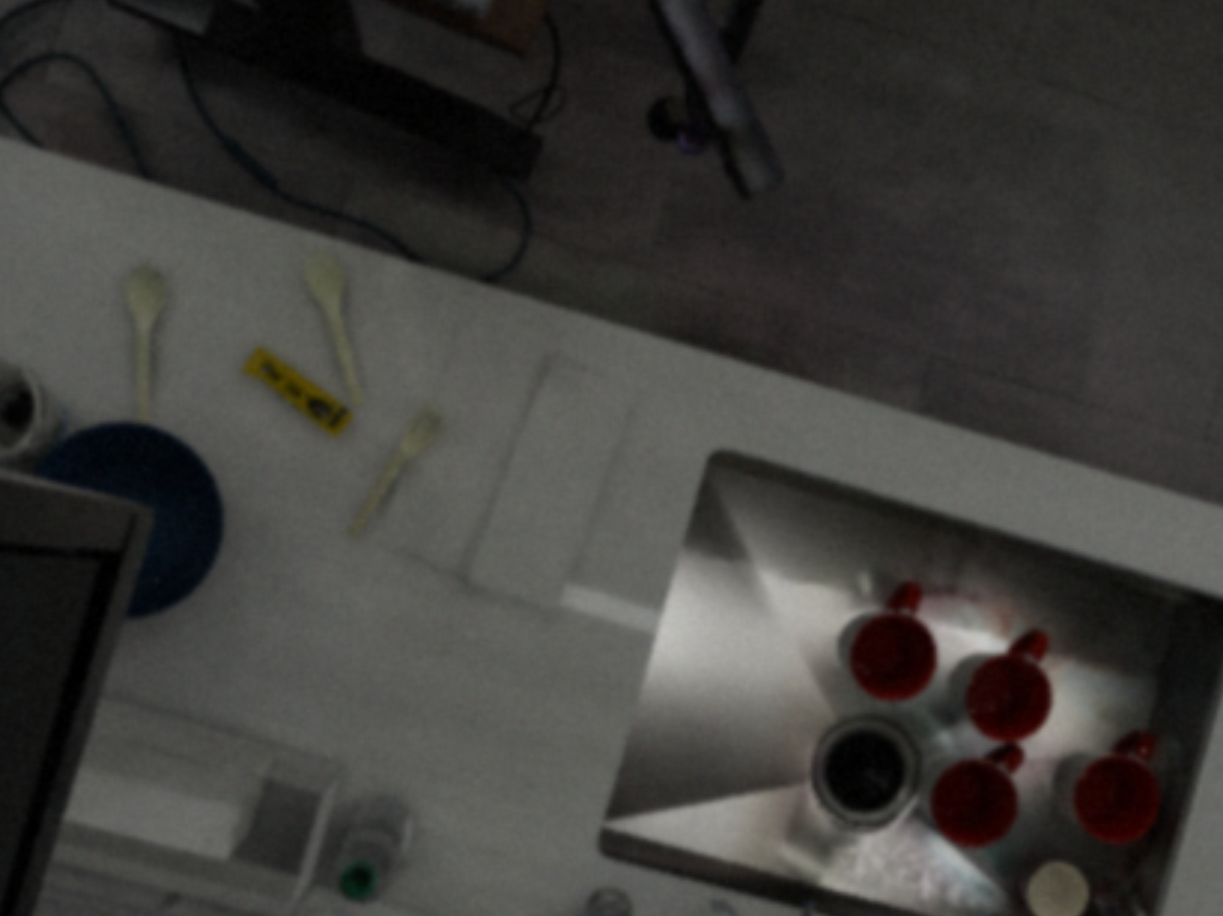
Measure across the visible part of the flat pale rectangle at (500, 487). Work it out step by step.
Actual size ~ 23.2 cm
Edge pixels: (462, 584), (553, 358)
Apparent size = sqrt((553 - 462)**2 + (584 - 358)**2) = 244 px
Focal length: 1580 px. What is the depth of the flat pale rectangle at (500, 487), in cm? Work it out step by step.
Depth = focal length * actual size / apparent size = 1580 * 23.2 / 244 = 150.2 cm
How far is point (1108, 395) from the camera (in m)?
2.469
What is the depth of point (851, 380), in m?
2.425
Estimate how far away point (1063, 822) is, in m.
1.743
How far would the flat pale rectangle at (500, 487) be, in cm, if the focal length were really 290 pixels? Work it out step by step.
Depth = focal length * actual size / apparent size = 290 * 23.2 / 244 = 27.6 cm
